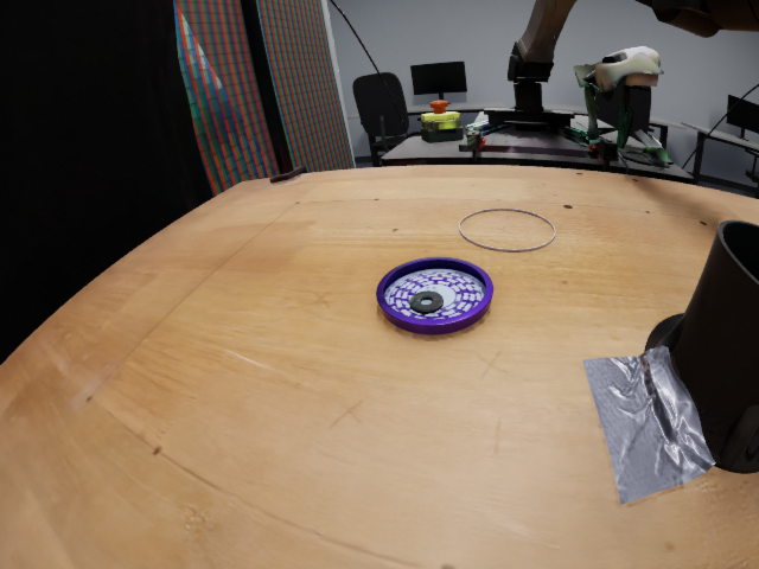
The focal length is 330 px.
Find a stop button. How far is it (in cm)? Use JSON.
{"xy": [451, 125], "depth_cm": 63.9}
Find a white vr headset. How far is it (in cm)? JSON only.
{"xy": [632, 64], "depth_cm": 35.7}
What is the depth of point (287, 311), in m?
0.200
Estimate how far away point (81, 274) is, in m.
0.356
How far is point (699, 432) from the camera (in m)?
0.078
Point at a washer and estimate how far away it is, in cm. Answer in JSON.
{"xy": [435, 305], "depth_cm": 17.8}
